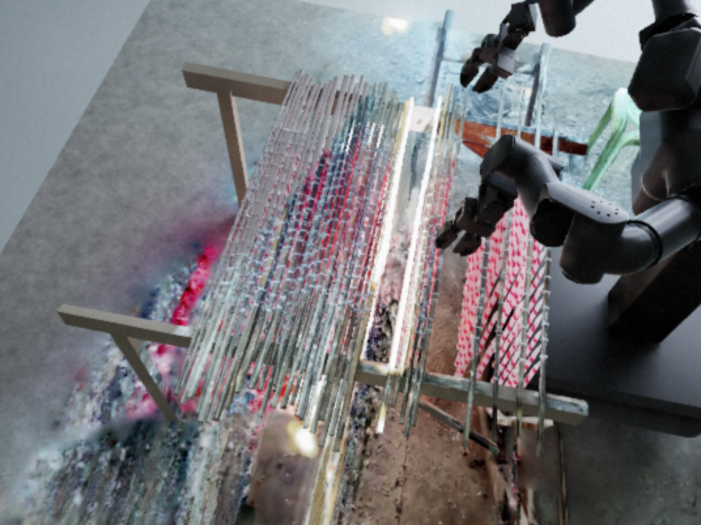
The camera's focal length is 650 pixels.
Operator: Report the point-to-point distance between the drying rack at pixel x=145, y=329 and point x=644, y=398. Reply in plain English.
Robot: roughly 4.4 feet
Operator: Would you say the grey rod at pixel x=436, y=286 lies more than 10 feet from where the camera is? Return a boolean.
Robot: False
Operator: Tell me the distance from the camera to point x=645, y=308. Reply in plain English.
Robot: Approximately 5.8 feet.
